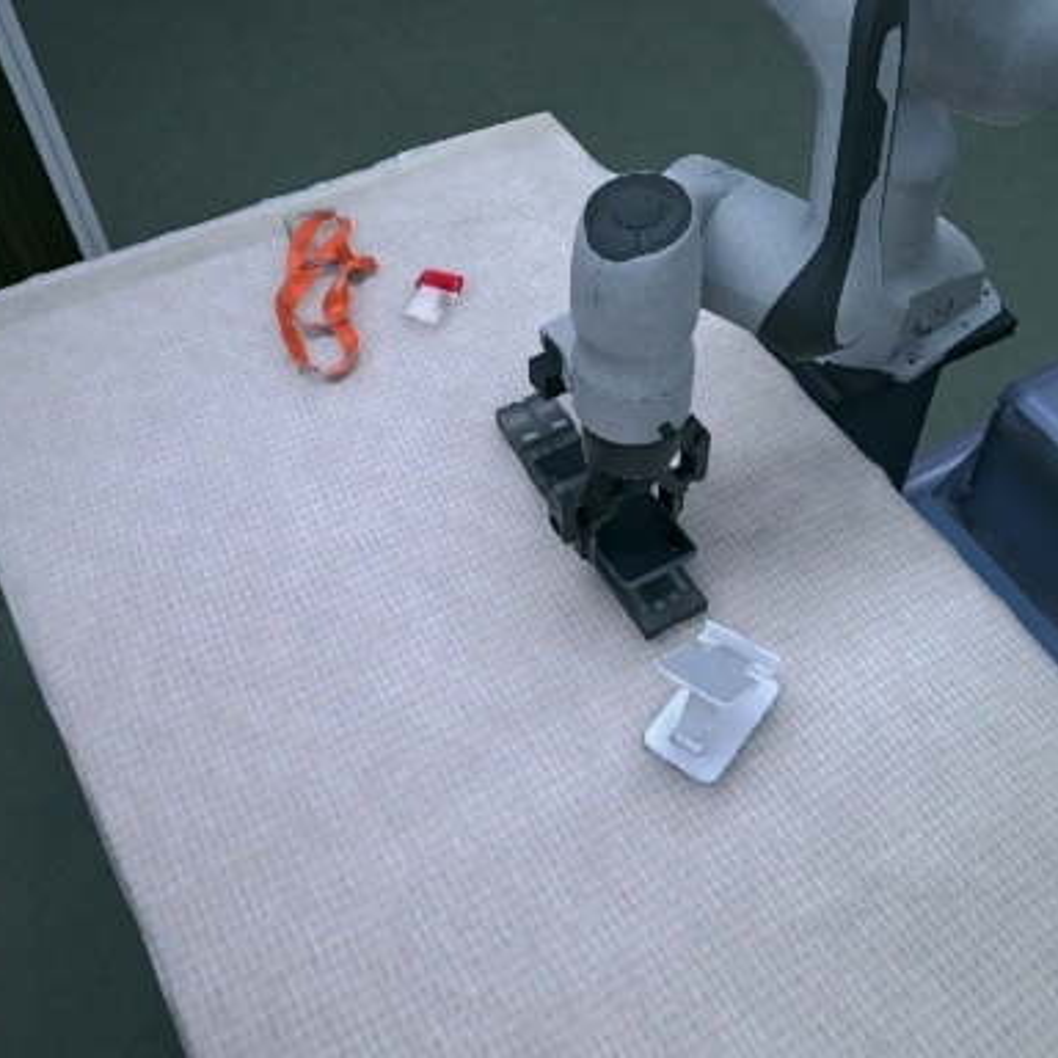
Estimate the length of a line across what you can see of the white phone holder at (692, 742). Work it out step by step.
Physical size ≈ 11.3 cm
Opposite edges: (663, 760), (743, 639)
Apparent size = √((743 − 663)² + (760 − 639)²) = 145 px
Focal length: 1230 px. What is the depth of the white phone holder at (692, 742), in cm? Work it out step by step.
Distance = focal length × physical size ÷ apparent size = 1230 × 11.3 ÷ 145 = 95.9 cm
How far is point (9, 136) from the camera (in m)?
1.652
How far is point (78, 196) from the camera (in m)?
1.795
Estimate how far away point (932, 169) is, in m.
1.033
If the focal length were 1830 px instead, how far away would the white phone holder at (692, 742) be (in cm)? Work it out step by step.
Distance = focal length × physical size ÷ apparent size = 1830 × 11.3 ÷ 145 = 142.6 cm
